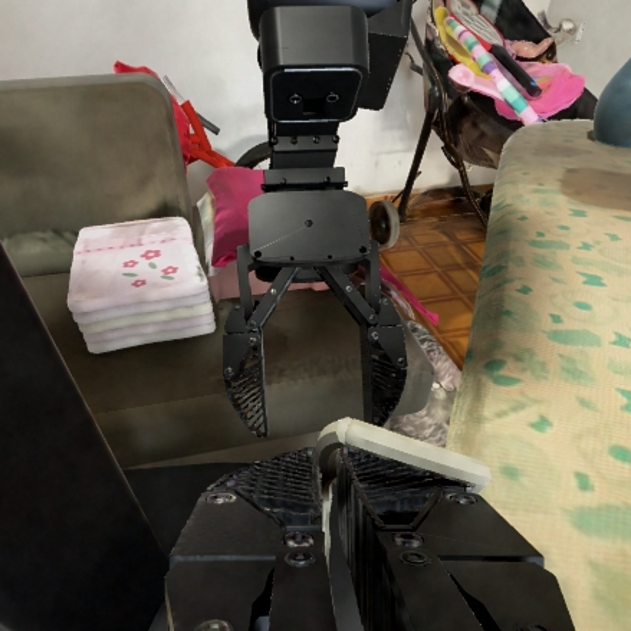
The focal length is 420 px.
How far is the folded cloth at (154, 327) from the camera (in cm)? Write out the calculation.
Real size ≈ 25.1 cm
Endpoints: (85, 340), (213, 317)
Size in the image = √((213 - 85)² + (340 - 317)²) = 130 px
Depth = focal length × real size / size in the image = 420 × 25.1 / 130 = 81.1 cm
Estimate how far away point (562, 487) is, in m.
0.178
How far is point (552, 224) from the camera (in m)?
0.363
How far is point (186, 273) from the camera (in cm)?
83.2
